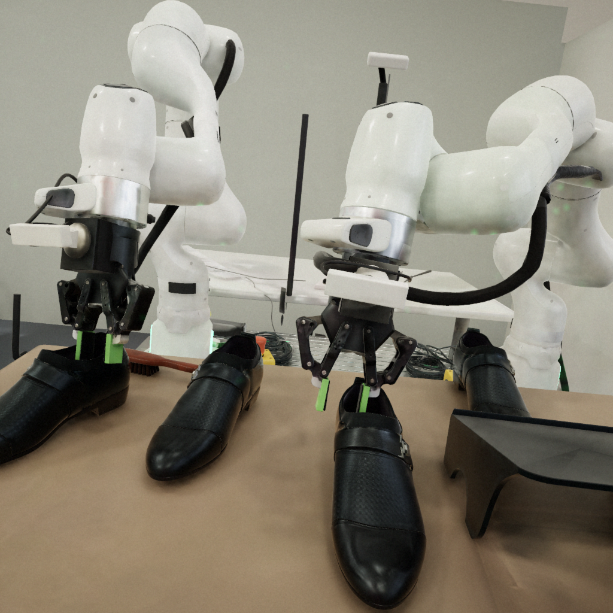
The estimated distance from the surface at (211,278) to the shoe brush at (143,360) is 851 millimeters.
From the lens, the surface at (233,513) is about 516 millimeters away.
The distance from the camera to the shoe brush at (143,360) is 814 millimeters.
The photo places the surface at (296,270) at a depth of 1933 millimeters.
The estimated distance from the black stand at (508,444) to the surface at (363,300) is 212 millimeters.
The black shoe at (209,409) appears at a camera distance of 609 millimeters.
